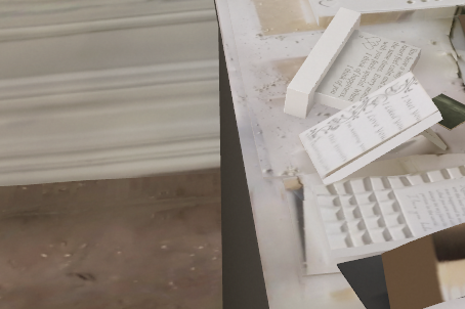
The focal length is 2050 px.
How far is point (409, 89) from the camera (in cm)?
299.1
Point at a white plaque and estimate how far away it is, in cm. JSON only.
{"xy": [325, 77], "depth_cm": 312.4}
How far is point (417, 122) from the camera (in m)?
2.928
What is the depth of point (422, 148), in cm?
301.7
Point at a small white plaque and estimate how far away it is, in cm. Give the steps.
Location: (365, 120)
Opposite edges: (316, 170), (435, 106)
Span in pixels = √((435 - 316)² + (170 - 106)²) = 135 px
Physical span ≈ 19.2 cm
Depth = focal length · physical span / span in pixels = 2050 · 19.2 / 135 = 291.6 cm
